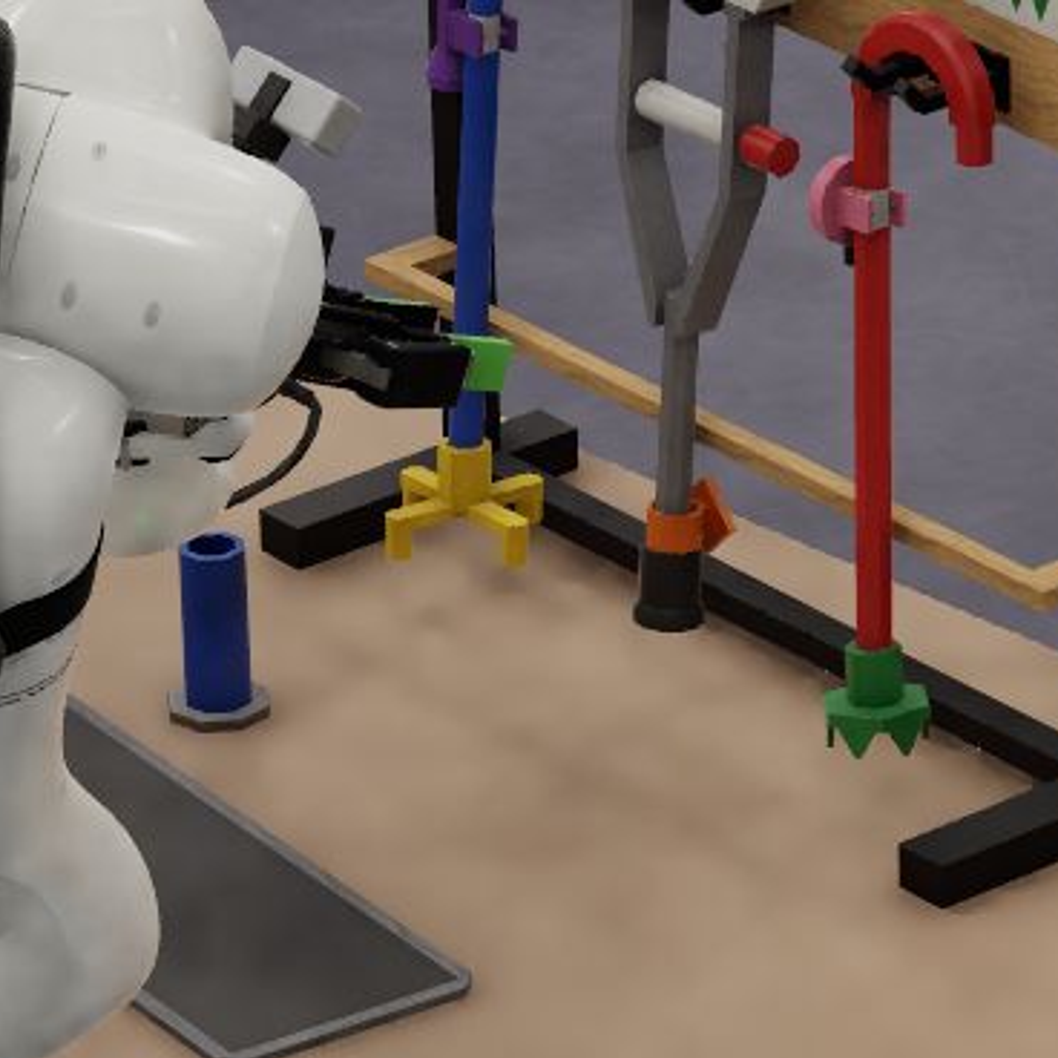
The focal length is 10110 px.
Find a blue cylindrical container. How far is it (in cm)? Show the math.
Pixel: (214, 599)
Endpoints: (218, 532), (218, 733)
Apparent size = 733 - 532 = 201 px
Actual size ≈ 9.2 cm
Distance from the camera = focal length * actual size / apparent size = 10110 * 9.2 / 201 = 462.7 cm
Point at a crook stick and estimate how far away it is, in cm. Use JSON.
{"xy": [869, 564], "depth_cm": 452.3}
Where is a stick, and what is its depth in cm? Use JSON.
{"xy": [475, 156], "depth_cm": 467.0}
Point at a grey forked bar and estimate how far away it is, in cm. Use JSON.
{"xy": [642, 50], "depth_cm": 456.3}
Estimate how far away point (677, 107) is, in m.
4.550
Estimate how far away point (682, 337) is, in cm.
458.8
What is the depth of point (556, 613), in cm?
474.6
